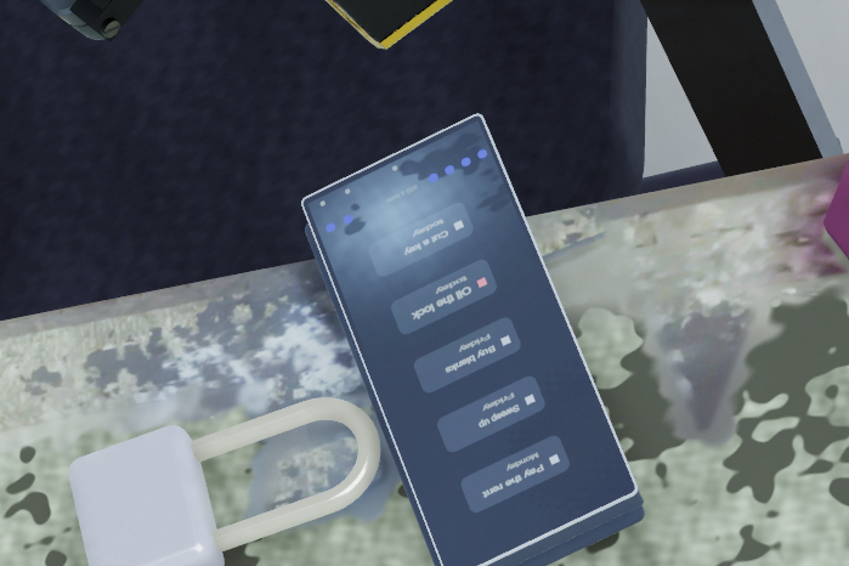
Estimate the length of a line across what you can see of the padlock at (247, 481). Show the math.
Actual size: about 11.2 cm
Opposite edges: (82, 540), (378, 436)
Size in the image = sqrt((378 - 82)^2 + (540 - 436)^2) = 314 px
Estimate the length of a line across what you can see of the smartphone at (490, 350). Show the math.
Actual size: about 7.5 cm
Opposite edges: (370, 400), (568, 318)
Size in the image = sqrt((568 - 370)^2 + (400 - 318)^2) = 214 px
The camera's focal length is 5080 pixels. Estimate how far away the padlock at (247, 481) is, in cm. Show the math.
Distance from the camera = focal length * actual size / size in the image = 5080 * 11.2 / 314 = 181.2 cm
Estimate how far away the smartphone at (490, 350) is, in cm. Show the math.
Distance from the camera = focal length * actual size / size in the image = 5080 * 7.5 / 214 = 178.0 cm
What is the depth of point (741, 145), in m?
2.163
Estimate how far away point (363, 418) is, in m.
1.800
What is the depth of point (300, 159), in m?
2.366
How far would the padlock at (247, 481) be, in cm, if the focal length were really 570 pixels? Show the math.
Distance from the camera = focal length * actual size / size in the image = 570 * 11.2 / 314 = 20.3 cm
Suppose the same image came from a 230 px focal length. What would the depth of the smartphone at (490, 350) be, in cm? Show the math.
Distance from the camera = focal length * actual size / size in the image = 230 * 7.5 / 214 = 8.1 cm
